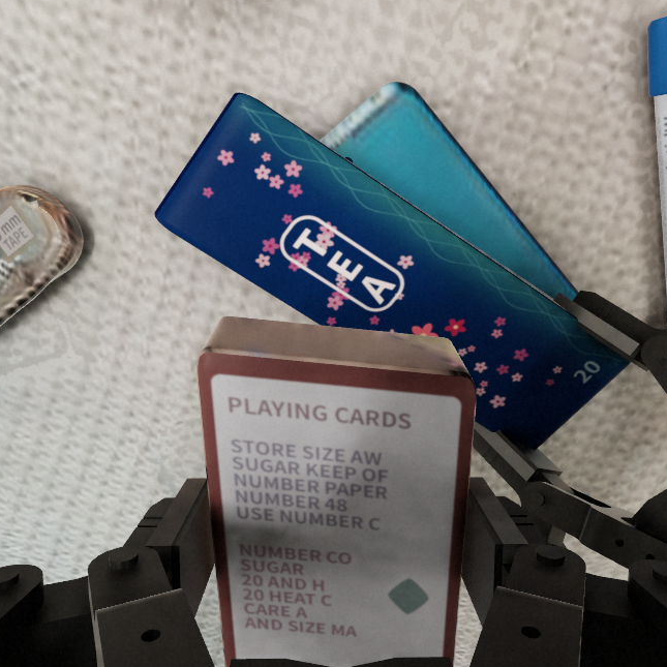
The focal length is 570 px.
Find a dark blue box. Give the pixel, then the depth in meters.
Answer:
(332,274), 0.199 meters

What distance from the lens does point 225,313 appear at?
24.6 cm

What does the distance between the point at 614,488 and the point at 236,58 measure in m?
0.260

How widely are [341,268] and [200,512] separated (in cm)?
9.9

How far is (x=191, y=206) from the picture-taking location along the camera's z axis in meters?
0.190

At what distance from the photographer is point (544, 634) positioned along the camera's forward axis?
77mm

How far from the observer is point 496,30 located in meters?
0.214

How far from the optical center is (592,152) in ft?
0.754

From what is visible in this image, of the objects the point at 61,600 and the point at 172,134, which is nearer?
the point at 61,600

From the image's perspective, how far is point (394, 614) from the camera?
14.4cm

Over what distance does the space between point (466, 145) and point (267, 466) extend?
15.9 centimetres

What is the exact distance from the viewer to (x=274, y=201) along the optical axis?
0.625 ft

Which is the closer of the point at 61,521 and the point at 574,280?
the point at 574,280

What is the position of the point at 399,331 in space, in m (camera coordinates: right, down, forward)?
(0.024, -0.001, 0.207)

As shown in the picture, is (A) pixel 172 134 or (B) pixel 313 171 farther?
(A) pixel 172 134

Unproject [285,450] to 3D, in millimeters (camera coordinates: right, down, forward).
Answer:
(-11, 26, 128)

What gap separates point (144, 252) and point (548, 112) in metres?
0.173

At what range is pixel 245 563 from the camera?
5.44 inches
